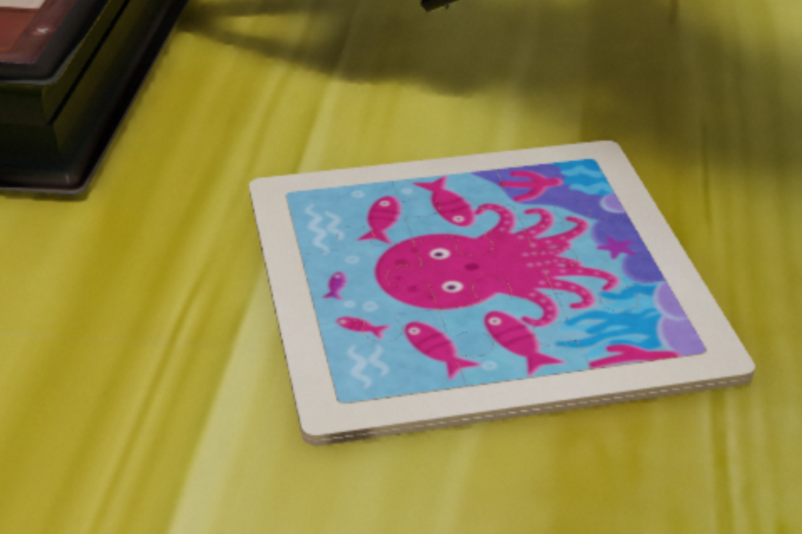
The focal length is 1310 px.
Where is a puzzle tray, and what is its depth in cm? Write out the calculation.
Position in the image: (290, 278)
Endpoints: (276, 313), (686, 254)
Size in the image = sqrt((686 - 276)**2 + (313 - 254)**2) = 414 px
Physical size ~ 11.1 cm
Depth = focal length * physical size / size in the image = 1310 * 11.1 / 414 = 35.1 cm
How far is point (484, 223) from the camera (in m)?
0.364
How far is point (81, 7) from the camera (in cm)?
38.2
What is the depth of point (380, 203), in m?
0.370
